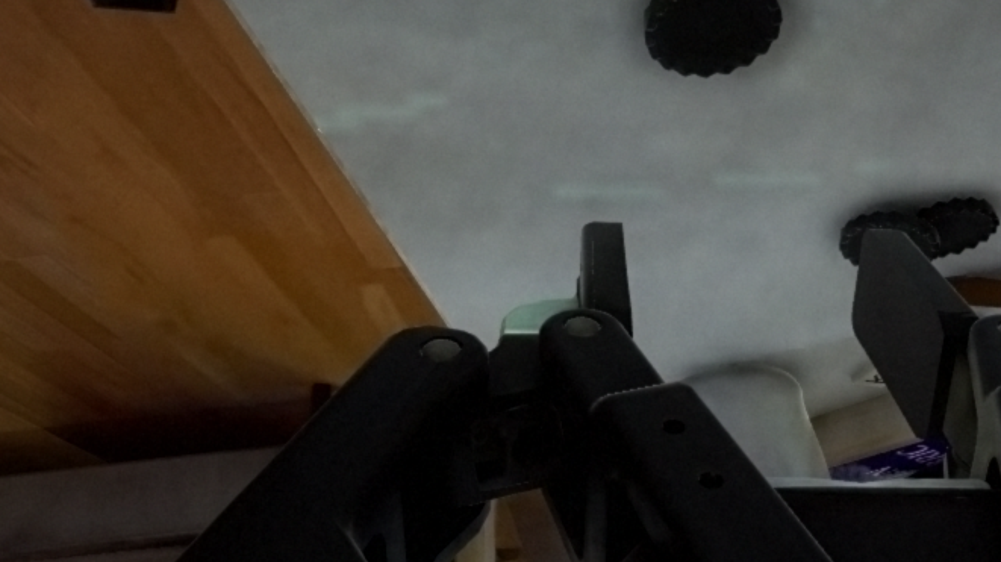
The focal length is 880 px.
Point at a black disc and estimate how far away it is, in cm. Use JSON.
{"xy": [677, 20], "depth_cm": 20.3}
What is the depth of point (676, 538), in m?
0.078
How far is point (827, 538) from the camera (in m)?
0.087
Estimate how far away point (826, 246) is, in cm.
31.1
